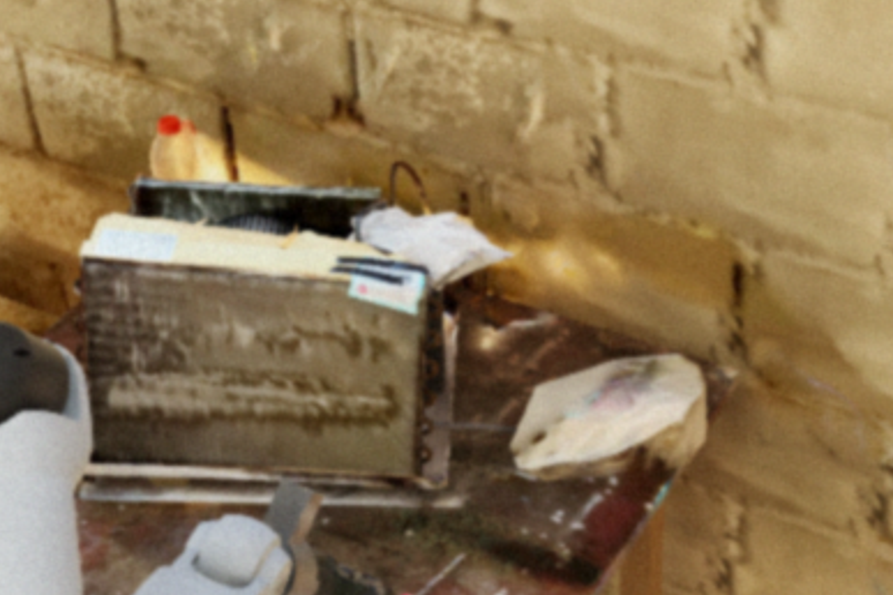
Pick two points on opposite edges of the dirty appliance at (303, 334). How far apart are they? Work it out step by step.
True size: about 48.2 cm
Edges: (73, 327), (456, 340)
Size in the image = sqrt((456 - 73)^2 + (340 - 327)^2) = 383 px
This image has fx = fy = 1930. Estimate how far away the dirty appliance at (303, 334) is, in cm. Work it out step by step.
Distance = focal length * true size / size in the image = 1930 * 48.2 / 383 = 242.9 cm
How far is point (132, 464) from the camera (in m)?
2.33
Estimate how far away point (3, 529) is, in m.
1.60
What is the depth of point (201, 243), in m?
2.23
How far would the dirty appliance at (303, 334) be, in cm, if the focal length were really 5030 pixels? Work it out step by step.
Distance = focal length * true size / size in the image = 5030 * 48.2 / 383 = 633.0 cm
